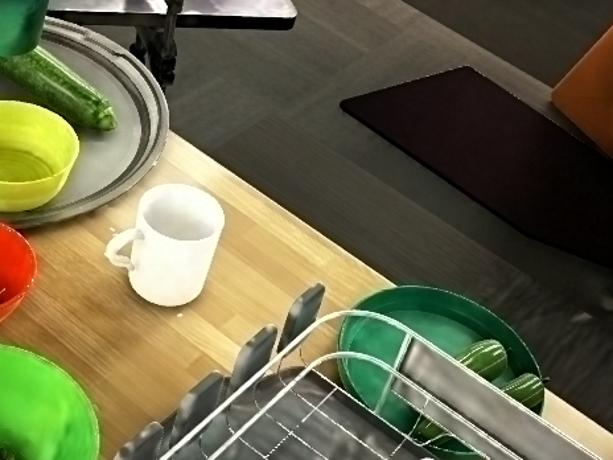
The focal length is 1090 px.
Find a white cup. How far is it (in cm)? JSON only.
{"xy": [169, 210], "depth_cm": 94.9}
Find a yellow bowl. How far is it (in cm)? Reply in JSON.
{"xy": [38, 161], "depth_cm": 102.8}
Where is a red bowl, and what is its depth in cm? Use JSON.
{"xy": [8, 266], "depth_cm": 89.5}
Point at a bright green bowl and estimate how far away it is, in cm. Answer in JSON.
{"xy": [35, 397], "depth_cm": 78.6}
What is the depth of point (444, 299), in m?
1.006
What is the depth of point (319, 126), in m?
2.505
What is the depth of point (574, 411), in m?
0.959
